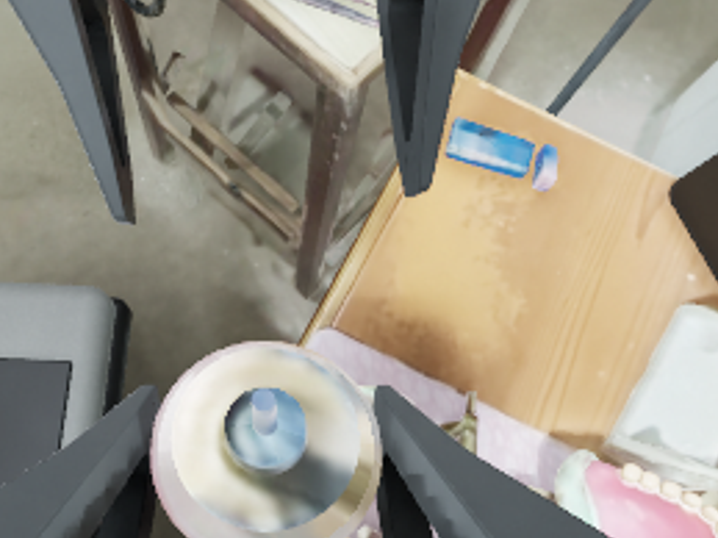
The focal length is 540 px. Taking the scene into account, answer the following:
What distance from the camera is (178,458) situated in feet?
0.233

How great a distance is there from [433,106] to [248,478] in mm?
109

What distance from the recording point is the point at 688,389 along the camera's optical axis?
1.025 feet

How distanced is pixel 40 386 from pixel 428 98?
812 millimetres

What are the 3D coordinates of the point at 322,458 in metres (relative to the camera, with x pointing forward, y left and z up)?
(0.074, 0.006, -0.028)

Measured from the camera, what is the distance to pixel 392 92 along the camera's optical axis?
0.177 m

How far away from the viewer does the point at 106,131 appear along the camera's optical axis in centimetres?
13.1

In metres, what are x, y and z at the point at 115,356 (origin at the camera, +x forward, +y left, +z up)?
(0.875, 0.429, -0.158)

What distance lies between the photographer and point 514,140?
36.1 centimetres

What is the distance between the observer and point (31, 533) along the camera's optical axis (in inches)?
2.04

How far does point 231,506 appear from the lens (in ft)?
0.228

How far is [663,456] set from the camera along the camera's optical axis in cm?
28.3

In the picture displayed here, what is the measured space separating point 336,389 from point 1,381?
868mm
